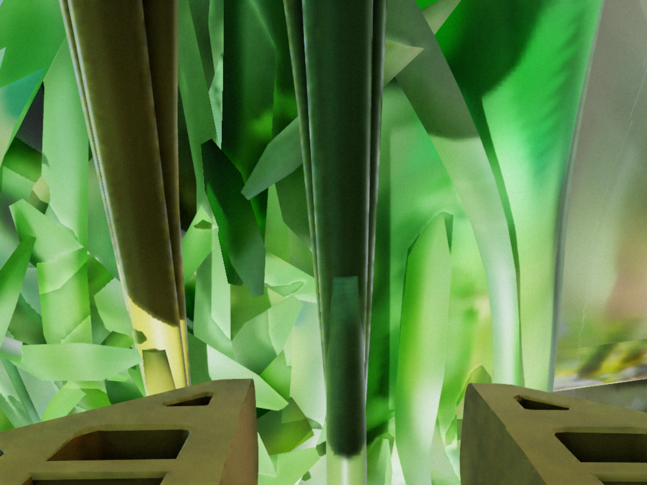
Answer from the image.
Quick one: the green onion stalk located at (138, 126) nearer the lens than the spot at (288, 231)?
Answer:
Yes.
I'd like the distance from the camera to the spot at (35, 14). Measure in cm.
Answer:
8.7 cm.
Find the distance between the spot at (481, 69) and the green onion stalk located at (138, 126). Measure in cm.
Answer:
6.0 cm.
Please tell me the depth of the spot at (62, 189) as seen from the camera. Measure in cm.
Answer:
9.9 cm.
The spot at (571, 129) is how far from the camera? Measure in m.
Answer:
0.149 m.
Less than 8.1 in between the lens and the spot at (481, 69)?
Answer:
Yes.
